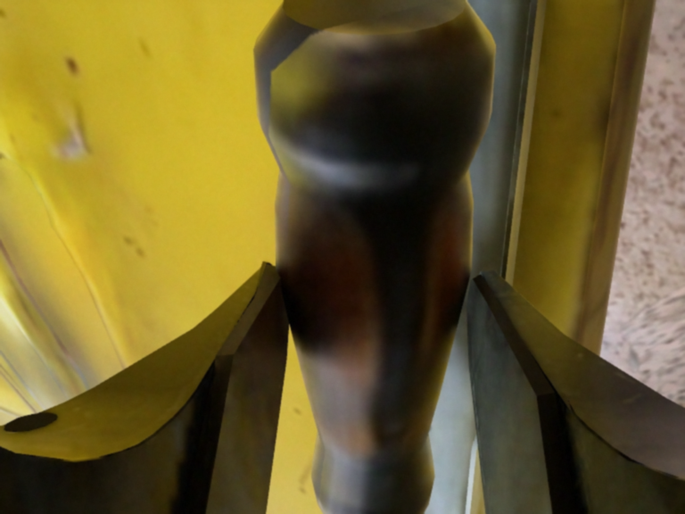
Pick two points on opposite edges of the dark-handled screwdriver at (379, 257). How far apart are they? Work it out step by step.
Real size ~ 3.5 cm
Opposite edges: (275, 257), (471, 257)
Size in the image = 471 - 275 = 196 px
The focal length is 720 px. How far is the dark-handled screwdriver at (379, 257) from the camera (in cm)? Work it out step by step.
Distance = focal length * real size / size in the image = 720 * 3.5 / 196 = 12.9 cm
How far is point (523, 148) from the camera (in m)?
0.154
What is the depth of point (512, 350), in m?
0.100
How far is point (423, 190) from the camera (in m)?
0.112
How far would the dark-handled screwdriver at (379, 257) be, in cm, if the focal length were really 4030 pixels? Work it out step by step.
Distance = focal length * real size / size in the image = 4030 * 3.5 / 196 = 72.0 cm
